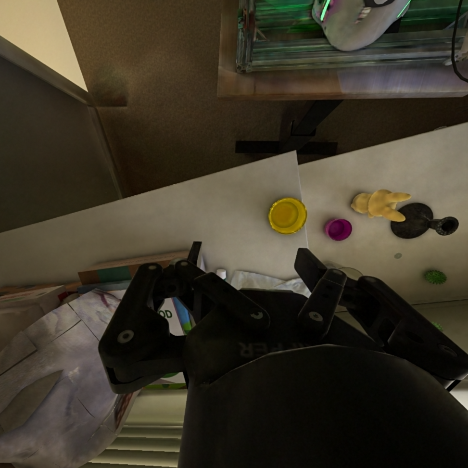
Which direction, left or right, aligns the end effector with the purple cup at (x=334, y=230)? Right.
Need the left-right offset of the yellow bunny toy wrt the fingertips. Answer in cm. Right: 33.3 centimetres.
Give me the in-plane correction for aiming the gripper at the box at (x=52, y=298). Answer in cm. Left: 34.9 centimetres / down: 16.2 centimetres.
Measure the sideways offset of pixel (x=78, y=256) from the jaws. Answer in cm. Left: 34.6 centimetres.
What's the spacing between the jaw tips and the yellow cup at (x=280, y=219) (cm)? 17.2 centimetres.
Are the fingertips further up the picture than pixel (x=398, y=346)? Yes.
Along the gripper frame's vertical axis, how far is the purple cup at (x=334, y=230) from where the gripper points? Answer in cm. Down: 9.7 centimetres.
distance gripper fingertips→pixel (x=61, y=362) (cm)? 30.8 centimetres.
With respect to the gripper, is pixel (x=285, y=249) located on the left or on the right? Right.
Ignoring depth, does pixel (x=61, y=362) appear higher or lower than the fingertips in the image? Lower.
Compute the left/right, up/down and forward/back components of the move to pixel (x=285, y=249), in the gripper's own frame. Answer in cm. Right: 9.6 centimetres / down: 7.2 centimetres / forward: 14.5 centimetres.
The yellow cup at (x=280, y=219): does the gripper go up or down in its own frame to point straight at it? Down.
